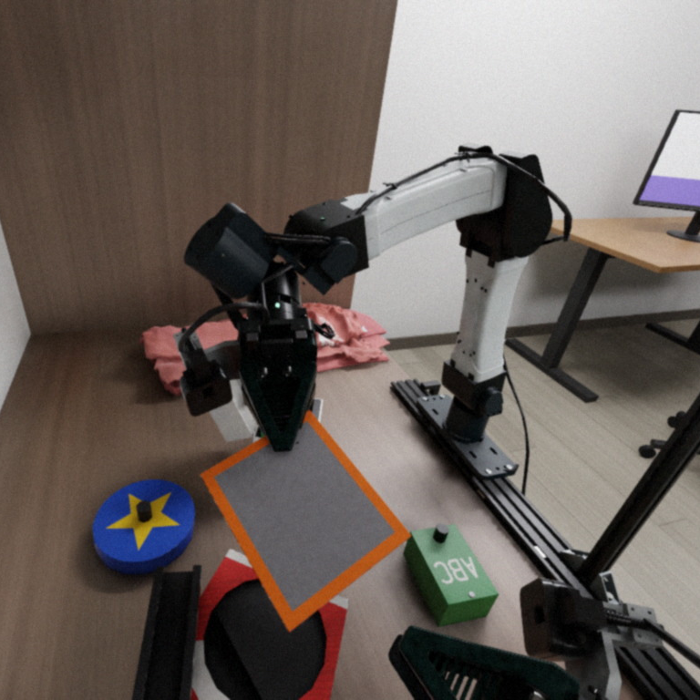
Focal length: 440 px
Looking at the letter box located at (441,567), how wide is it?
Around 3.1 in.

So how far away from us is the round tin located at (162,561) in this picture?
Around 21.7 in.

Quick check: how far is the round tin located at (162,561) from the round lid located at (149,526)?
Around 1.9 in.

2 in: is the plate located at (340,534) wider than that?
Yep.

